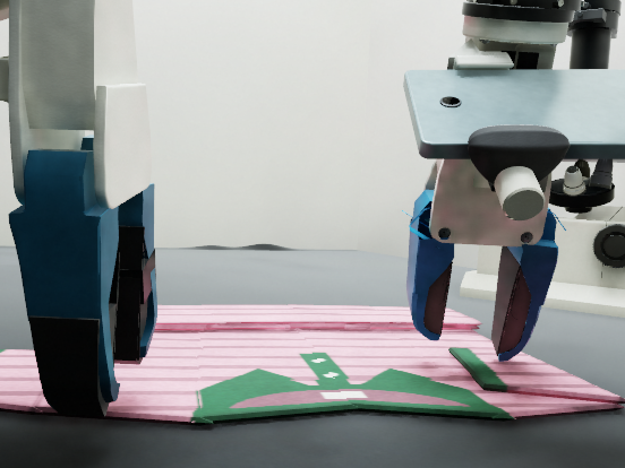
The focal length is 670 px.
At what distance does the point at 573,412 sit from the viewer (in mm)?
373

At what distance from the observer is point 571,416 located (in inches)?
14.73

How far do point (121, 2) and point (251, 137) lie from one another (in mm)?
1120

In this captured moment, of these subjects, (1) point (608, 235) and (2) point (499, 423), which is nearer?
(2) point (499, 423)

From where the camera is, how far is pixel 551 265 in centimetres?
40.7

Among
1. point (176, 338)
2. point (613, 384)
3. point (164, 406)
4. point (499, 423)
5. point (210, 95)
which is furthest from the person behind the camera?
point (210, 95)

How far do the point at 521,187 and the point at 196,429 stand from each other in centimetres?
18.4

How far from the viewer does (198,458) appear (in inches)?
11.10

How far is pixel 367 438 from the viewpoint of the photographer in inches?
12.58

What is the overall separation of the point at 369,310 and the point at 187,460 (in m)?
0.35

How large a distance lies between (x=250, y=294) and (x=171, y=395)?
0.41 metres

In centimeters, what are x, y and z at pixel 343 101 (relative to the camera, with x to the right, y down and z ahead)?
(6.9, -29.6, 150.3)

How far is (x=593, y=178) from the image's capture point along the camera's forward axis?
31.20 inches

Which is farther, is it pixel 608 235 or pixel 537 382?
pixel 608 235

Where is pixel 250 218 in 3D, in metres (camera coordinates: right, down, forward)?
(-0.129, -0.032, 1.404)

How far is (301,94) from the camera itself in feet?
4.74

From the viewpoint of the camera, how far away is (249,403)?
1.133ft

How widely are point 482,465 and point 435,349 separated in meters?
0.21

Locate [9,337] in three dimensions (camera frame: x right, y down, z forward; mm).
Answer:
(-219, 75, 480)

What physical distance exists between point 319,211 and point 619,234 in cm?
81.5

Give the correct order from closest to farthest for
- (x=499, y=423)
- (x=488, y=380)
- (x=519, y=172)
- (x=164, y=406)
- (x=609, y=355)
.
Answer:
(x=519, y=172) → (x=164, y=406) → (x=499, y=423) → (x=488, y=380) → (x=609, y=355)

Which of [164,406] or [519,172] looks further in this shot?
[164,406]

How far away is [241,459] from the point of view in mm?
284
